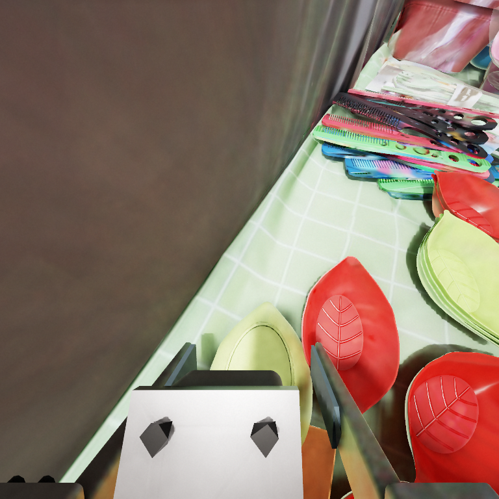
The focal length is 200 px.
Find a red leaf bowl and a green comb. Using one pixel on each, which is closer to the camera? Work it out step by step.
Red leaf bowl: at (490, 199), depth ≈ 21.5 cm
Green comb: at (396, 147), depth ≈ 24.2 cm
Comparison: 21.5 < 24.2
Answer: red leaf bowl
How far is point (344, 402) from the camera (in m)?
0.08
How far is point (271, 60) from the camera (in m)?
0.12
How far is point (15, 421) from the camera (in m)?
0.08
